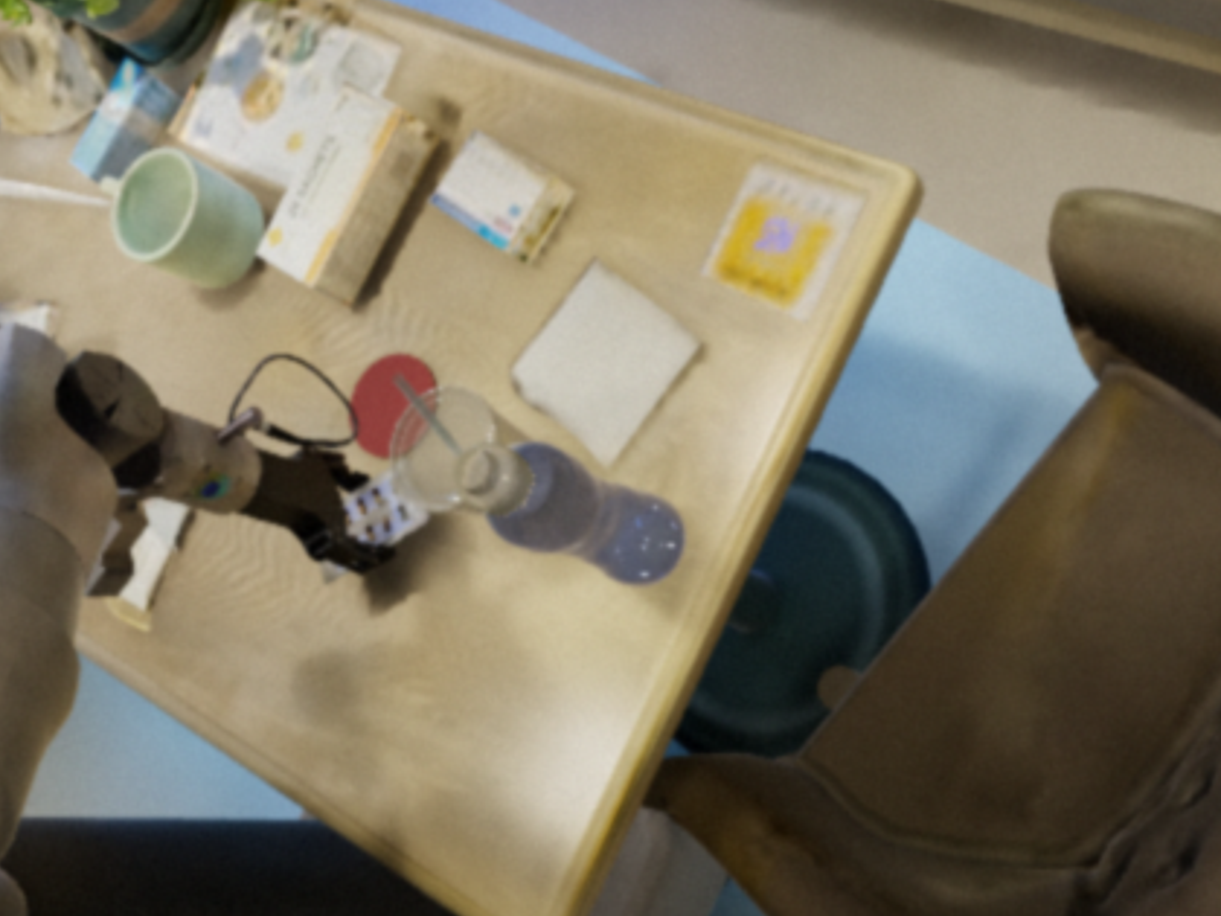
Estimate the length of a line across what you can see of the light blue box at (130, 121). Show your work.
Actual span ~ 10.9 cm
Opposite edges: (95, 180), (156, 79)
Span in the image = sqrt((156 - 95)**2 + (180 - 79)**2) = 118 px
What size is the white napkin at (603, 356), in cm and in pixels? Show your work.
Actual span ~ 11.9 cm
Opposite edges: (554, 421), (649, 299)
Span in the image = sqrt((649 - 554)**2 + (421 - 299)**2) = 155 px
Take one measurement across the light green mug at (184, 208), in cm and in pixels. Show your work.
Actual span ~ 9.8 cm
Opposite edges: (151, 265), (209, 166)
Span in the image = sqrt((209 - 151)**2 + (265 - 166)**2) = 115 px
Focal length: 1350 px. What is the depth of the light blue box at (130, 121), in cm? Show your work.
Distance from the camera = focal length * actual span / span in the image = 1350 * 10.9 / 118 = 124.7 cm
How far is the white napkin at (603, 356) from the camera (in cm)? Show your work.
Distance from the camera = focal length * actual span / span in the image = 1350 * 11.9 / 155 = 103.6 cm
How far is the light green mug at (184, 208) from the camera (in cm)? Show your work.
Distance from the camera = focal length * actual span / span in the image = 1350 * 9.8 / 115 = 115.0 cm
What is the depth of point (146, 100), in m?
1.241
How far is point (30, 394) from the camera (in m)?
0.724
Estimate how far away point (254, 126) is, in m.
1.225
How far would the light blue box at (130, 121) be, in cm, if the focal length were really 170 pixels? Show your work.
Distance from the camera = focal length * actual span / span in the image = 170 * 10.9 / 118 = 15.7 cm
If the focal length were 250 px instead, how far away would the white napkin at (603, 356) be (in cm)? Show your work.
Distance from the camera = focal length * actual span / span in the image = 250 * 11.9 / 155 = 19.2 cm
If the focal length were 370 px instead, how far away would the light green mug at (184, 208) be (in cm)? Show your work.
Distance from the camera = focal length * actual span / span in the image = 370 * 9.8 / 115 = 31.5 cm
